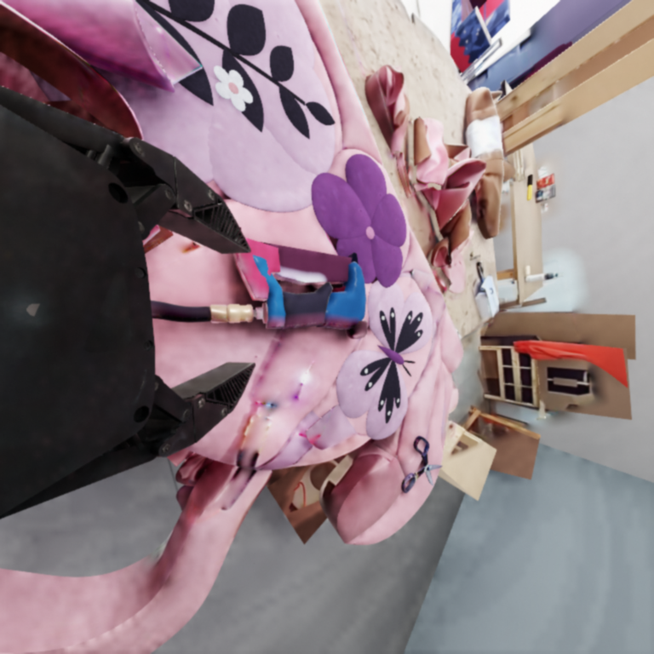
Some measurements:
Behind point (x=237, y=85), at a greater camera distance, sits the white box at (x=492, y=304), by 71.9cm.
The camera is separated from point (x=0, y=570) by 20.7cm.
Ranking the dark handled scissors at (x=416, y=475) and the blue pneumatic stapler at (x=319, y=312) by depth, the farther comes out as the dark handled scissors.
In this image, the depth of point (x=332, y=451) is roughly 36.4cm.
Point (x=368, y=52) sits 51.4cm from the camera.
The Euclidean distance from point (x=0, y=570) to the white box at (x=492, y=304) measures 146.2cm.
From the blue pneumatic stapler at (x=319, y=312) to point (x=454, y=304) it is 78.0cm.
